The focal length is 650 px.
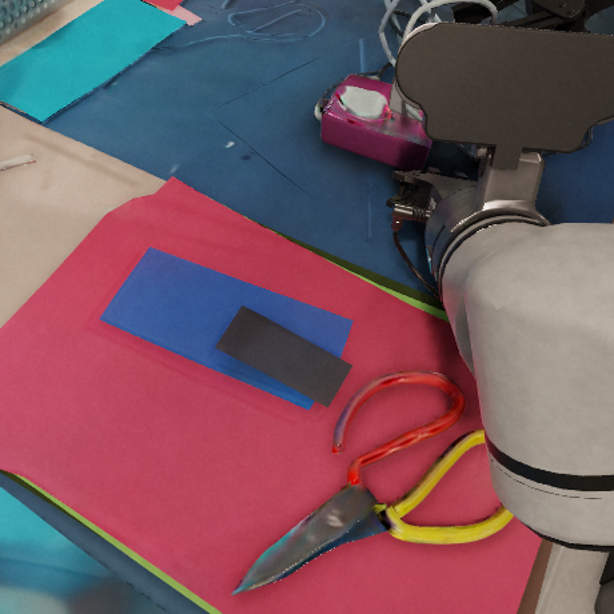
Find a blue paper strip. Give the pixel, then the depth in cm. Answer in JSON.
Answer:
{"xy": [168, 304], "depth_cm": 44.8}

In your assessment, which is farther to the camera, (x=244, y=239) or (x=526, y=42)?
(x=244, y=239)

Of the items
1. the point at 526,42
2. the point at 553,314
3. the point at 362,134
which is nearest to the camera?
the point at 553,314

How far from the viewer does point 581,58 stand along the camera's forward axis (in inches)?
10.80

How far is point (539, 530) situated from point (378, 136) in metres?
0.419

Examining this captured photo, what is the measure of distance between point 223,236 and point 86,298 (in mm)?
114

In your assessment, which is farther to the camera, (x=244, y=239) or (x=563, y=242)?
(x=244, y=239)

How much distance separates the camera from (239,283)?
46.7 cm

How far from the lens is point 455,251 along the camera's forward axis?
0.290 m

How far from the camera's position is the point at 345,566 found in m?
0.359

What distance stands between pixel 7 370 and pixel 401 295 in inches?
10.94

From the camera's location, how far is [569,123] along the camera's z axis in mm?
284

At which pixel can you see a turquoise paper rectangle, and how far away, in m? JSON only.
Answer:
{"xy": [70, 60], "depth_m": 0.612}

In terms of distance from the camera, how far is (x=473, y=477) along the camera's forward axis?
0.403 m

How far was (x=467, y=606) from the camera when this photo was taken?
356 millimetres

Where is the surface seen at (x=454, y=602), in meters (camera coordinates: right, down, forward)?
(0.080, 0.161, 0.356)

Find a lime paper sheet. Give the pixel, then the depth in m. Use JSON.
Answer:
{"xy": [62, 505], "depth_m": 0.358}

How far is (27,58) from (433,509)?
0.540 metres

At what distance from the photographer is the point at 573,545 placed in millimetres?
194

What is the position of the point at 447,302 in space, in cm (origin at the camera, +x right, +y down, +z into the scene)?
(5.9, -0.2, 27.9)

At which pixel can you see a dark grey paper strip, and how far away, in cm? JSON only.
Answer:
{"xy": [258, 333], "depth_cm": 44.0}
